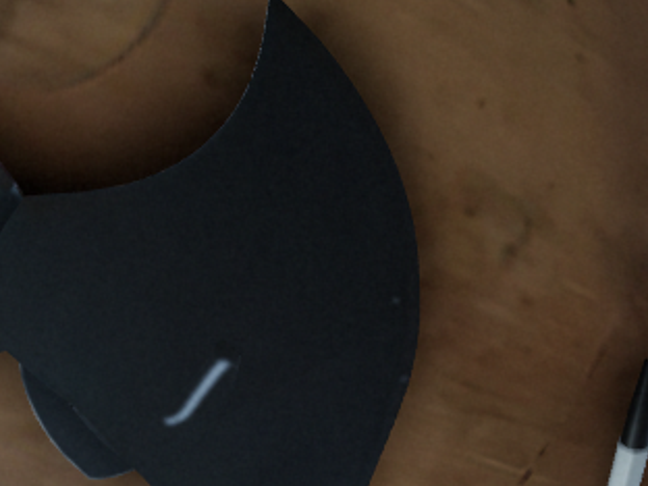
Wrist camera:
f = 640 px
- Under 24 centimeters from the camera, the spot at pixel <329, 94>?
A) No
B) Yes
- B) Yes
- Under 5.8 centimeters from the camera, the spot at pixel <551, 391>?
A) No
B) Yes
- A) No
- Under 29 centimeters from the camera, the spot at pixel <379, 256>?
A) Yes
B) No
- A) Yes
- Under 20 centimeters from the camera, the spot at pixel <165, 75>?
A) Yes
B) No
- A) Yes
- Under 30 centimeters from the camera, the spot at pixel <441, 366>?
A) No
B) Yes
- B) Yes
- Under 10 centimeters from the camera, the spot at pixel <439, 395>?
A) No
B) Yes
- A) No
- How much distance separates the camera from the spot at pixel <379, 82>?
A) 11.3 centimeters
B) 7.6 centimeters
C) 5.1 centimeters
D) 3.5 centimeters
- A) 11.3 centimeters
